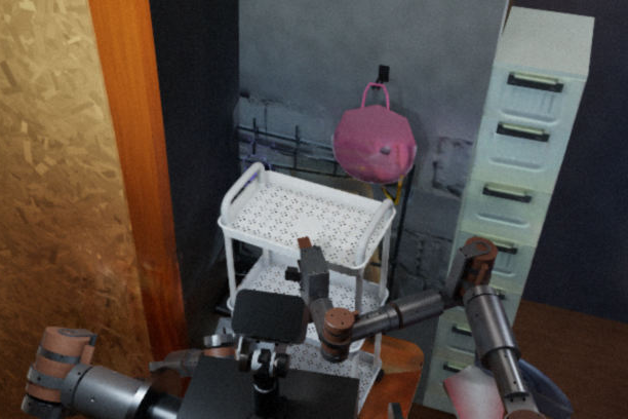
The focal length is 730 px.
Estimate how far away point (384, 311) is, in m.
1.427
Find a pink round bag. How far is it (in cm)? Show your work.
Pixel: (382, 158)
Opposite edges: (343, 114), (413, 160)
Span in pixels = √((413 − 343)² + (160 − 114)²) = 84 px
True span ≈ 22.7 cm
Distance = focal length × true span ÷ span in pixels = 730 × 22.7 ÷ 84 = 197.3 cm
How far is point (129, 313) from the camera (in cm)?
203.0
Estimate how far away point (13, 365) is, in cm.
235.7
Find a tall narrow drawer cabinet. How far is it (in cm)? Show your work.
Pixel: (512, 157)
Opposite edges: (475, 150), (558, 174)
Span in pixels = √((558 − 475)² + (174 − 150)²) = 86 px
True span ≈ 23.0 cm
Distance = focal length × true span ÷ span in pixels = 730 × 23.0 ÷ 86 = 195.2 cm
